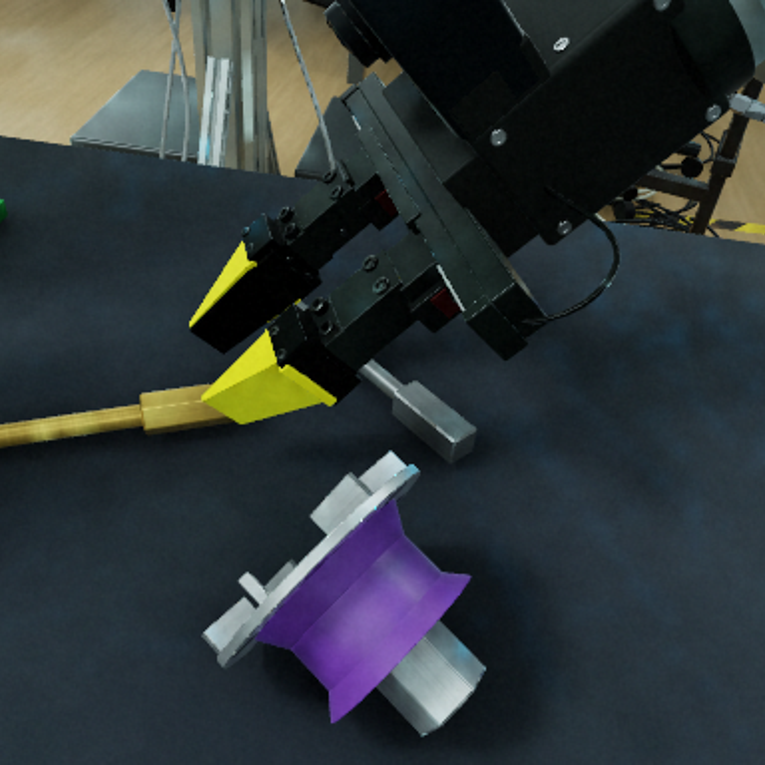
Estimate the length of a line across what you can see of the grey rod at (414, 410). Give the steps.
Actual span ≈ 1.6 cm
Endpoints: (403, 424), (430, 392)
Span in pixels = √((430 - 403)² + (424 - 392)²) = 42 px
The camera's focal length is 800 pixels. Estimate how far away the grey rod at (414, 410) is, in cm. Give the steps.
Depth = focal length × actual span / span in pixels = 800 × 1.6 / 42 = 30.5 cm
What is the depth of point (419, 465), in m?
0.291
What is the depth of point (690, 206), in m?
2.005
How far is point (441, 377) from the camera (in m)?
0.328
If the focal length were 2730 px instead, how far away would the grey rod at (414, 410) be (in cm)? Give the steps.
Depth = focal length × actual span / span in pixels = 2730 × 1.6 / 42 = 104.0 cm
